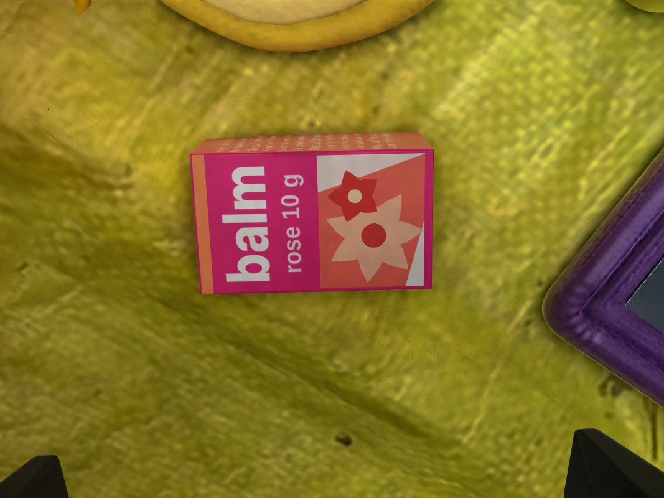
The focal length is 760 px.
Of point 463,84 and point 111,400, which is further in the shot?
point 111,400

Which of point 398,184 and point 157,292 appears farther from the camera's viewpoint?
point 157,292

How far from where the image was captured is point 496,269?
207mm

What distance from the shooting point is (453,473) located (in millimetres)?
215

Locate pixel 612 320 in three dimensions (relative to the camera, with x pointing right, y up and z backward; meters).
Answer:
(0.074, -0.019, -0.199)

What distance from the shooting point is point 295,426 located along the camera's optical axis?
218mm

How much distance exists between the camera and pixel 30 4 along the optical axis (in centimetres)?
17.8

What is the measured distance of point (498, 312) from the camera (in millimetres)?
208

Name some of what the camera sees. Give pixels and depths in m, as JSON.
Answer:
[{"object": "small pink box", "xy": [291, 229], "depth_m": 0.170}]

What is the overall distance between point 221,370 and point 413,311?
5.6 cm

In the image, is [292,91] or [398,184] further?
[292,91]

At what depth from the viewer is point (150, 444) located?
0.716 ft

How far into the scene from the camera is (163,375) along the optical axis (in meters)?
0.212

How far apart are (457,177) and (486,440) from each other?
0.073 m

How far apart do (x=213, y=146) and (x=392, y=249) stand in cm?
4.7

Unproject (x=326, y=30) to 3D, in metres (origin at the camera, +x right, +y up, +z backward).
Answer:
(-0.001, 0.050, -0.173)

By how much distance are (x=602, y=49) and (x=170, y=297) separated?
0.417 feet

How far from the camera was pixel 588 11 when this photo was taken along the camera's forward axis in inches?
7.40
